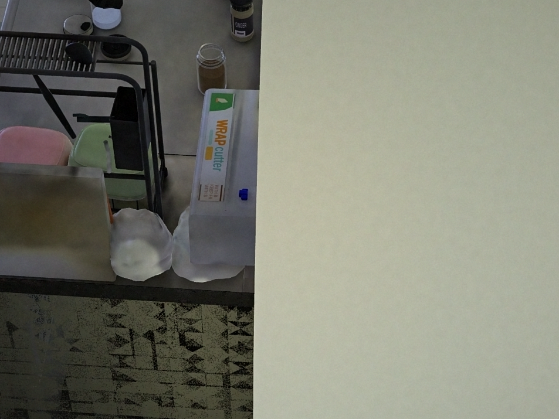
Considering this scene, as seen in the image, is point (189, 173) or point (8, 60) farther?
point (189, 173)

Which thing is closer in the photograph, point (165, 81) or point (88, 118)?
point (88, 118)

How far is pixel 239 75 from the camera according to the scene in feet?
9.06

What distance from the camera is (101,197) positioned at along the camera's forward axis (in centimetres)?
230.9

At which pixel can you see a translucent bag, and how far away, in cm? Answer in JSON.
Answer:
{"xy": [134, 252], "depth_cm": 240.0}

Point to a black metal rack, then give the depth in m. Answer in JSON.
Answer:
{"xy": [81, 53], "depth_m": 2.181}

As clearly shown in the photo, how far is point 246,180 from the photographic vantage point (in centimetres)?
241.8

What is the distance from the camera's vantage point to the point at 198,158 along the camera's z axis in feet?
8.08

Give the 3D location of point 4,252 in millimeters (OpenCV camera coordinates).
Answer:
(-429, 67, 2435)

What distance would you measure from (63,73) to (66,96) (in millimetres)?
552

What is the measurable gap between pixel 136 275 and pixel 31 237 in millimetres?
174

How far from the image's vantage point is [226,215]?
92.69 inches

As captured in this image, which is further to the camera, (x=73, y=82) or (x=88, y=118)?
(x=73, y=82)

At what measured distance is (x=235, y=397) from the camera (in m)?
2.71

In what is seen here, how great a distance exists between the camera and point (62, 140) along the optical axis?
8.293ft

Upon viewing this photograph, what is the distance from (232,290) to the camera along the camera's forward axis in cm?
246.8

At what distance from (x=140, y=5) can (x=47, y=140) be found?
0.45 m

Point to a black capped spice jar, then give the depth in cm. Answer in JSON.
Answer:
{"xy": [245, 25], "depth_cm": 277.9}

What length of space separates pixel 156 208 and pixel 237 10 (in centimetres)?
42.5

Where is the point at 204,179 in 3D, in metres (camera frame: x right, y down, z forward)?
(-0.116, -0.046, 2.419)
